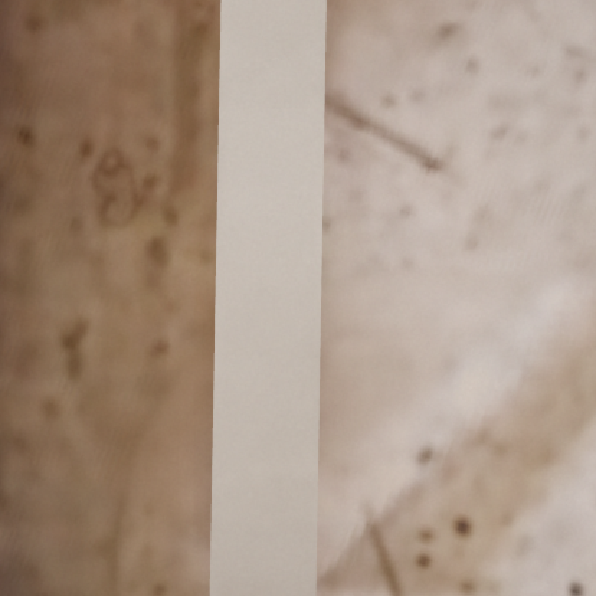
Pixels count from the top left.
the surface at (311, 364) distance to camera (millimetres): 73
the surface at (245, 229) distance to camera (millimetres): 73
the surface at (269, 419) distance to camera (millimetres): 72
the surface at (256, 484) distance to camera (millimetres): 71
the surface at (323, 71) distance to camera (millimetres): 75
the surface at (311, 285) distance to camera (millimetres): 73
the surface at (308, 295) range from camera (millimetres): 73
